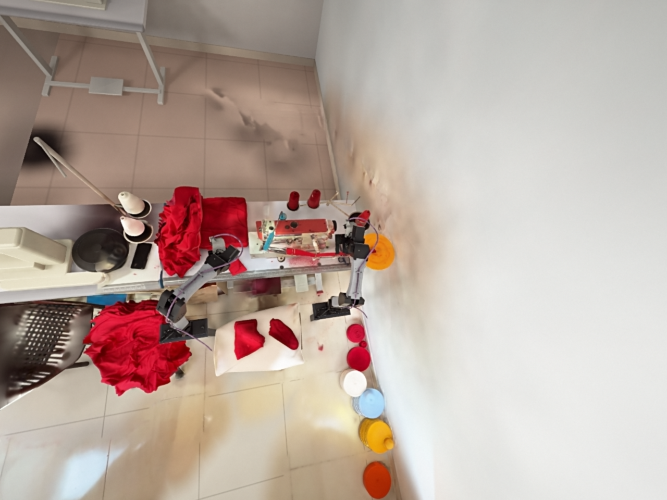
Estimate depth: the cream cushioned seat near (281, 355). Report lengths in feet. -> Around 5.6 feet.
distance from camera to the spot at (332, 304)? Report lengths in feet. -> Roughly 4.7 feet.
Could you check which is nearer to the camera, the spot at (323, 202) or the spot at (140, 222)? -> The spot at (140, 222) is closest.
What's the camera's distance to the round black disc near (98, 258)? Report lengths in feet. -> Its depth is about 4.4 feet.
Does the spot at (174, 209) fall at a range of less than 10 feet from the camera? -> Yes.
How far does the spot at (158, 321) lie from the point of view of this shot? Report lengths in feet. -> I'd estimate 5.1 feet.
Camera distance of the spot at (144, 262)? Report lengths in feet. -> Somewhere near 4.7 feet.
